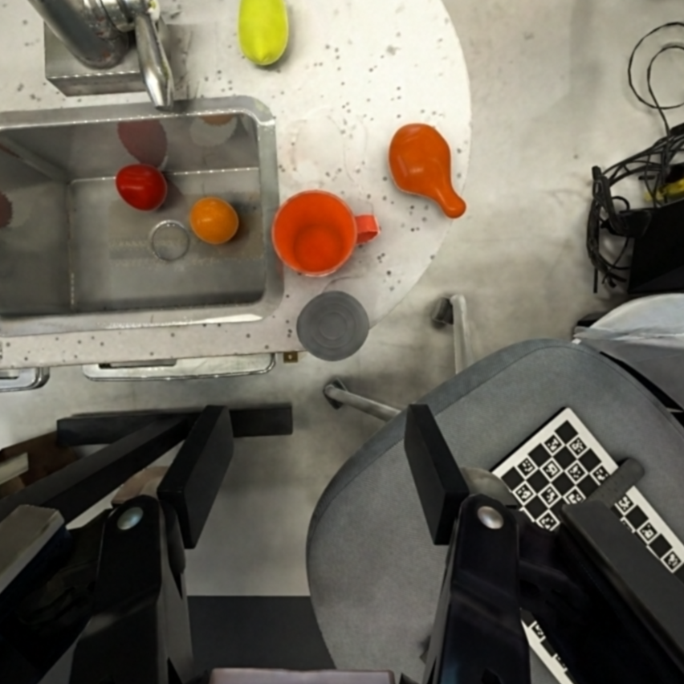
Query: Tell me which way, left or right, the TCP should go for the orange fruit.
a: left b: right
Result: a: left
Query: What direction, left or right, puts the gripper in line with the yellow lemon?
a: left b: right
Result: a: left
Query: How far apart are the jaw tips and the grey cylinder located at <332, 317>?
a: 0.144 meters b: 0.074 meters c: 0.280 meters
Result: b: 0.074 meters
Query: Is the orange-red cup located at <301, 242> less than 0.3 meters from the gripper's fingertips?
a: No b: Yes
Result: b: Yes
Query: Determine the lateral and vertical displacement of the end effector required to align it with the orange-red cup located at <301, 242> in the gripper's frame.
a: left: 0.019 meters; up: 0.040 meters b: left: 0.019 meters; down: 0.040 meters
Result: a: left: 0.019 meters; up: 0.040 meters
